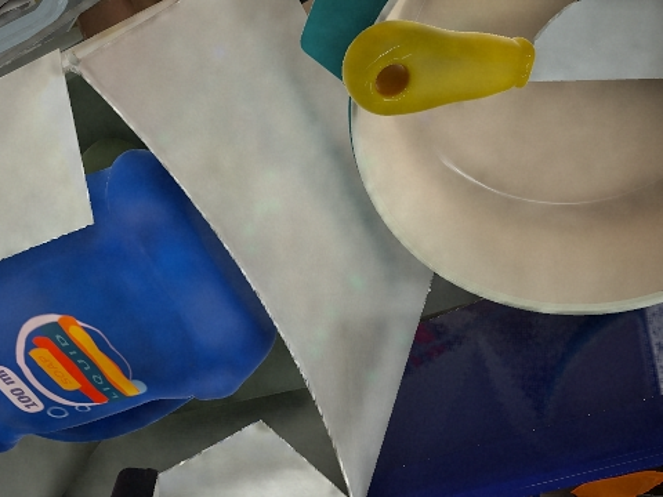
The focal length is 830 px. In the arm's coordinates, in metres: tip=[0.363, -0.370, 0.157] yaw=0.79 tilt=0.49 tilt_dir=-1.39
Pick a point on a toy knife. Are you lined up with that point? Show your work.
Toy knife: pixel (609, 42)
Spot straight below the gripper: (461, 163)
Offset right in the image ≈ 0.034 m
Offset up in the image ≈ 0.059 m
Image right, in the arm's axes = (cos(yaw), sin(yaw)) = (cos(0.79), sin(0.79)) = (0.704, 0.710)
Image up, in the arm's axes = (-sin(yaw), cos(yaw)) = (-0.710, 0.704)
Move = offset right · image right + offset up · image up = 0.034 · (0.704, 0.710) + 0.059 · (-0.710, 0.704) = (-0.018, 0.066) m
Goal = tip + move = (0.363, -0.370) + (-0.018, 0.066) = (0.345, -0.304) m
Length of the move = √((-0.018)² + 0.066²) = 0.068 m
Lined up (within 0.02 m)? 0.068 ≥ 0.02, so no
